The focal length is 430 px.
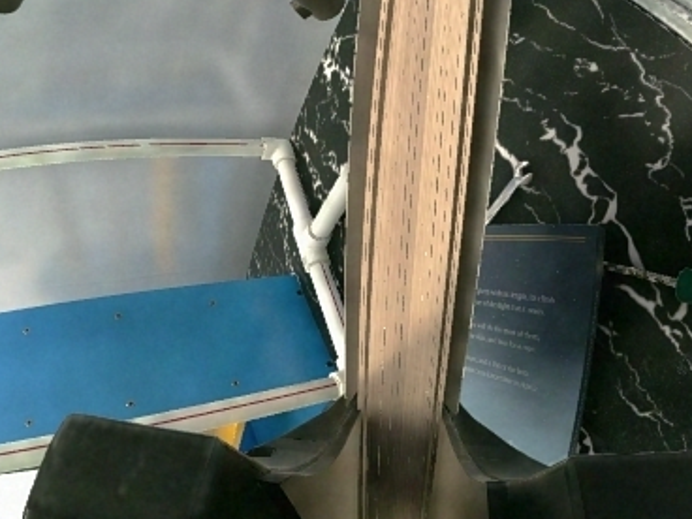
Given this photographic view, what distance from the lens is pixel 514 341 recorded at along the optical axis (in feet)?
0.839

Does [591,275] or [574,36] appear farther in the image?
[574,36]

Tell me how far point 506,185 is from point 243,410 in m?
0.311

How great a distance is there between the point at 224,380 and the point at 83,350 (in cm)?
18.7

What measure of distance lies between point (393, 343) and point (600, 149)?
21.6 cm

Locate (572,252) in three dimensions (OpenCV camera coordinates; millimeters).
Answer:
(132, -7, 225)

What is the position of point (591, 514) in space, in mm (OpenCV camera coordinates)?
(19, 20, 26)

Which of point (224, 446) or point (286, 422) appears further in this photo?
point (286, 422)

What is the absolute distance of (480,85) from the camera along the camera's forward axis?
9.9cm

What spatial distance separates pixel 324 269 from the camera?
0.528 metres

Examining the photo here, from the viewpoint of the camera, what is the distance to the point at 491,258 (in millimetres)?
282

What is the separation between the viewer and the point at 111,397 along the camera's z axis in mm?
426

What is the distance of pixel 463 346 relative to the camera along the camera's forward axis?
0.326ft

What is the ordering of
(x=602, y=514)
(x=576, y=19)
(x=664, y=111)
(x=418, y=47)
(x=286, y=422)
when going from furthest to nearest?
(x=286, y=422) → (x=576, y=19) → (x=664, y=111) → (x=418, y=47) → (x=602, y=514)

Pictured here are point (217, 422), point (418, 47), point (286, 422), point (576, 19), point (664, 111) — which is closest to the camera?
point (418, 47)

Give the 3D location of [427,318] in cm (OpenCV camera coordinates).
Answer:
(1.9, 1.4, 9.8)

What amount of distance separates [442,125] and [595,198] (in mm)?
197

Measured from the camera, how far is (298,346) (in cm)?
56.2

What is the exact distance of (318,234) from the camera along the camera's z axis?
520 mm

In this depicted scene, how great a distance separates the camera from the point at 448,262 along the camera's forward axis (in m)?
0.099

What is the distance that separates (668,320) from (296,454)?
0.227 metres

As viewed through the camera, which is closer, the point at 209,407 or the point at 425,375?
the point at 425,375

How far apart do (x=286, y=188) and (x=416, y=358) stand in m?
0.519
